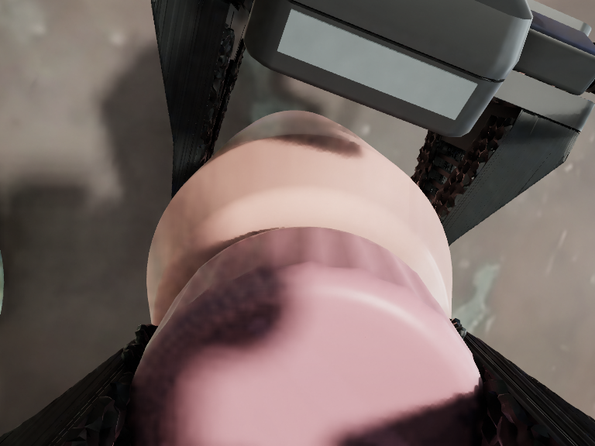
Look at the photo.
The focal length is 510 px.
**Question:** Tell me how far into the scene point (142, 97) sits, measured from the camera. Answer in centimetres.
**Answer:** 28.1 cm

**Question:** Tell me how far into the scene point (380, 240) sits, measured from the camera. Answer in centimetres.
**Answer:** 9.7 cm

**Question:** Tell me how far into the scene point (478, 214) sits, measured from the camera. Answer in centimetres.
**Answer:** 15.6 cm

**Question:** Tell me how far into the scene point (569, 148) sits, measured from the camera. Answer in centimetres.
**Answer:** 14.2 cm

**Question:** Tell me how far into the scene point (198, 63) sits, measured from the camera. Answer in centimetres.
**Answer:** 13.7 cm

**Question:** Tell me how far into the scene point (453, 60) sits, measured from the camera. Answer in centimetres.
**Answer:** 7.6 cm

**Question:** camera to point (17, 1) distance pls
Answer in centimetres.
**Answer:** 25.4 cm

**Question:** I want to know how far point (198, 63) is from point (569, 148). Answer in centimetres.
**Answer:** 10.4 cm

